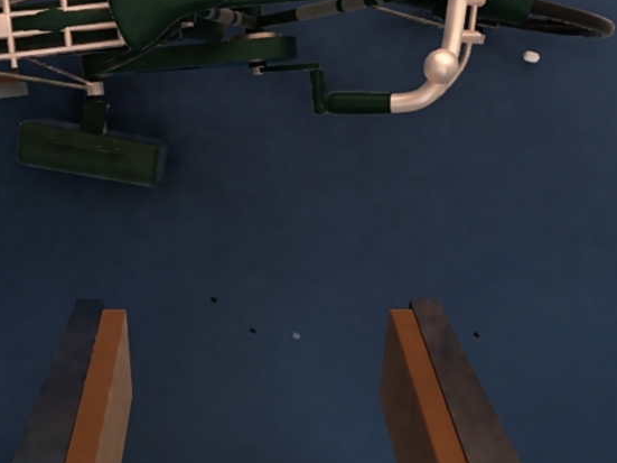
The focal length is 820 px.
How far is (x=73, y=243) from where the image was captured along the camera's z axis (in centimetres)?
26.9

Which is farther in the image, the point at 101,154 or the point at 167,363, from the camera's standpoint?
the point at 167,363

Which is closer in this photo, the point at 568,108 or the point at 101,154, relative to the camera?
the point at 101,154

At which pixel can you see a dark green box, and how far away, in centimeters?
[118, 151], 23.2 centimeters

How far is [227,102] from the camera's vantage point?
0.268 meters

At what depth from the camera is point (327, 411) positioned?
286 millimetres

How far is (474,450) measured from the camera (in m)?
0.086

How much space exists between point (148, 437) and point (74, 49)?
0.150 metres

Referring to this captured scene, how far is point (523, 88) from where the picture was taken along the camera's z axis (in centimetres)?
27.7

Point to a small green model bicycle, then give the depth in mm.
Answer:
(158,17), 167 mm

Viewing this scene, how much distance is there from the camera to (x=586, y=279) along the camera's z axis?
0.942ft

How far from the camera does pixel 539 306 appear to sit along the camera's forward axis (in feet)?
0.942

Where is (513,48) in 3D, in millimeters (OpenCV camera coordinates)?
(65, -58, 275)

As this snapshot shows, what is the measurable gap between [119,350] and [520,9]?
0.140m

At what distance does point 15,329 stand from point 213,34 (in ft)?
0.417

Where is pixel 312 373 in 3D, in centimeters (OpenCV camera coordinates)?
(0.1, 4.9, 28.4)

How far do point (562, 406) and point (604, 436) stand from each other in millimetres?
19

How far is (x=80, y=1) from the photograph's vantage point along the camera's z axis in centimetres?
18.3
